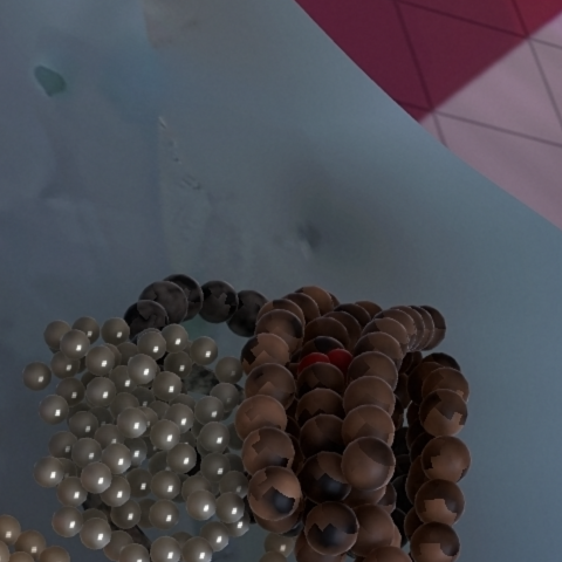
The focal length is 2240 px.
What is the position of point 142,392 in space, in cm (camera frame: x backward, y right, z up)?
(-39.6, -2.4, -2.0)

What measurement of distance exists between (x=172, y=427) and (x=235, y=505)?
0.017m

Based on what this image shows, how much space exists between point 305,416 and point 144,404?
0.093 ft

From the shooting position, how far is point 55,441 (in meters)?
0.384

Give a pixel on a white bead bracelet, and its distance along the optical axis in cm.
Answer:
[153, 417], 38.8 cm

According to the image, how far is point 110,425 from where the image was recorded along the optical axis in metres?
0.385

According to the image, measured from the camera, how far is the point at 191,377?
0.439 metres

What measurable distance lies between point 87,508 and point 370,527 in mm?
51

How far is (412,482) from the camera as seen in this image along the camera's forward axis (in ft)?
1.391

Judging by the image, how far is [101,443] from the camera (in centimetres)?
38.4

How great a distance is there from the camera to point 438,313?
17.63 inches

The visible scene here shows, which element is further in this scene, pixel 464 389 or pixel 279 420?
pixel 464 389

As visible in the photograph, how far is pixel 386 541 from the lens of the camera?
38.6 cm

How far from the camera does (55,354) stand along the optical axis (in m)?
0.398

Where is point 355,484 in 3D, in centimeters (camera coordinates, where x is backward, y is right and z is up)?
(-37.9, 1.3, -3.4)

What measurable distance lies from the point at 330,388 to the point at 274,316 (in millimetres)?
19

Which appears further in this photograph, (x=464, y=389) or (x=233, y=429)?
(x=464, y=389)
